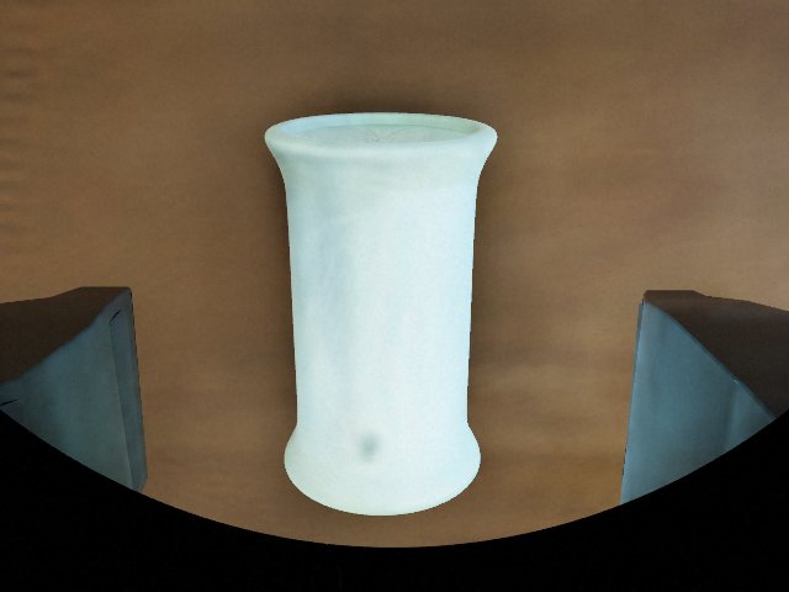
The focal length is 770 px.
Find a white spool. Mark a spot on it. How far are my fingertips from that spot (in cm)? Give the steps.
Where the fingertips would meet: at (380, 376), depth ≈ 8.4 cm
White spool: at (385, 408), depth ≈ 10.0 cm
Forward = object depth − fingertip depth = 10.0 − 8.4 = 1.6 cm
Right of the fingertips ≈ 0.0 cm
Down from the fingertips ≈ 0.6 cm
Straight-line distance = √(forward² + right² + down²) = √(1.6² + 0.0² + 0.6²) = 1.7 cm
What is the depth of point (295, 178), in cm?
9.4
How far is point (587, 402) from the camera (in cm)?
13.1
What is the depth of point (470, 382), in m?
0.13
